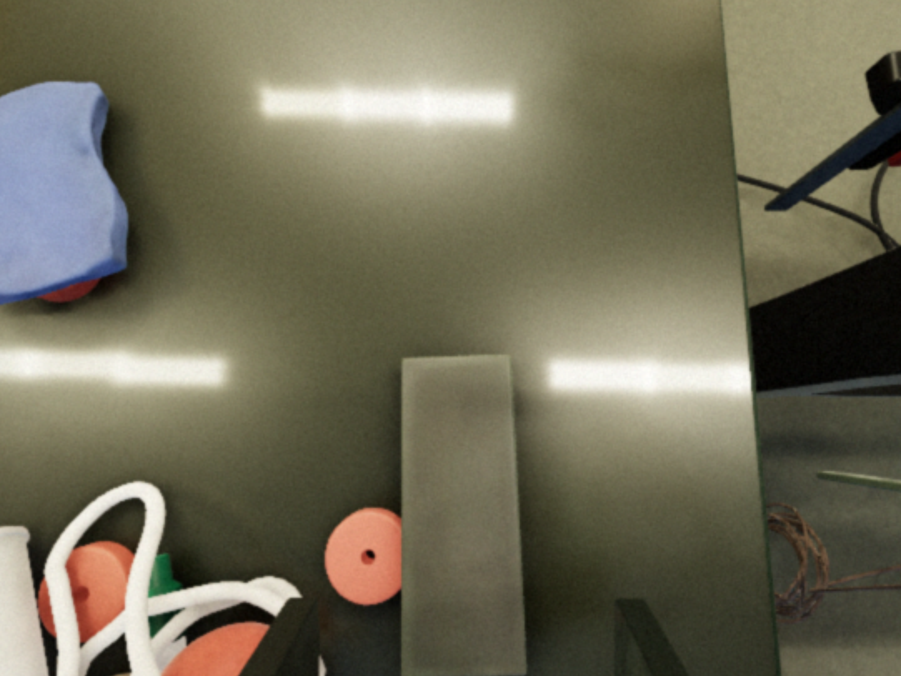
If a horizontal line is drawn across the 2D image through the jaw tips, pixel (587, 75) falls above it.
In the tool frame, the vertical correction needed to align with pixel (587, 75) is 20.5 cm up.
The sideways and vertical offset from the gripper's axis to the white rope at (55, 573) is 16.2 cm left and 2.7 cm down.
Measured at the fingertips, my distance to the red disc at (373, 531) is 9.6 cm.
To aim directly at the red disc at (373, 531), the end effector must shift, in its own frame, down.
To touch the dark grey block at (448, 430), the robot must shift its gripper 0.9 cm left, 2.7 cm up and 8.0 cm forward.
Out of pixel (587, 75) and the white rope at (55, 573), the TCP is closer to the white rope at (55, 573).
